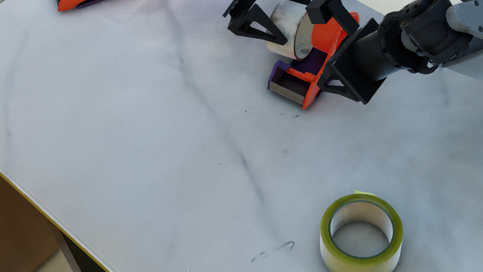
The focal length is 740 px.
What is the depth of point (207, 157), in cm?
105.7
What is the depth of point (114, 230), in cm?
98.5
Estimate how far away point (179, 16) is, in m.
1.254
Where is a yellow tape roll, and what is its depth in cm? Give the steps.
Position in the image: (358, 267)
Edges: (320, 230), (401, 244)
Apparent span = sqrt((401 - 320)^2 + (244 - 230)^2) = 82 px
Real span ≈ 10.0 cm
Depth = focal length * real span / apparent span = 740 * 10.0 / 82 = 90.2 cm
